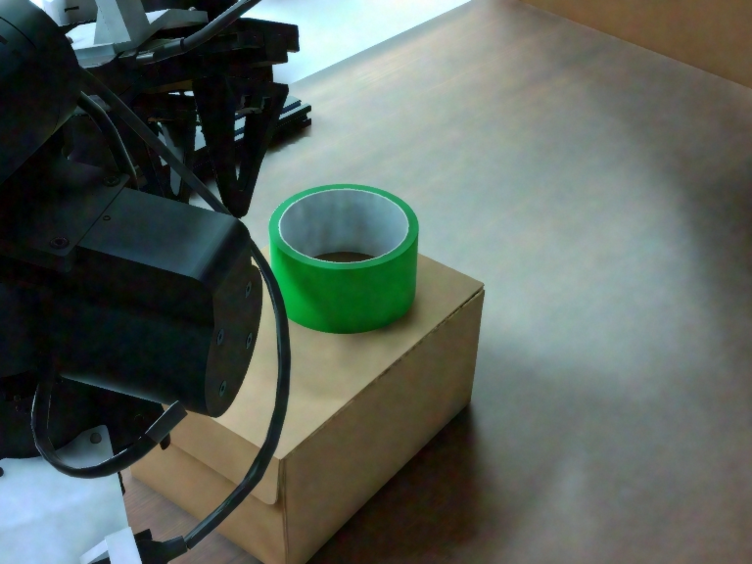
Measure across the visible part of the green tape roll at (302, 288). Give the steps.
True size ~ 8.7 cm
Edge pixels: (270, 258), (416, 258)
Size in the image = 416 - 270 = 146 px
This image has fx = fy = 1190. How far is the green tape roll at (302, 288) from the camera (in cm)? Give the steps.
Distance = focal length * true size / size in the image = 1190 * 8.7 / 146 = 70.9 cm
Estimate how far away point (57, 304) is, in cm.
40.9
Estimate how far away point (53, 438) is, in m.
0.477
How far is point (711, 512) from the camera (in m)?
0.736
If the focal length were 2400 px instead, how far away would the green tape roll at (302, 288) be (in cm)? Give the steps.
Distance = focal length * true size / size in the image = 2400 * 8.7 / 146 = 143.0 cm
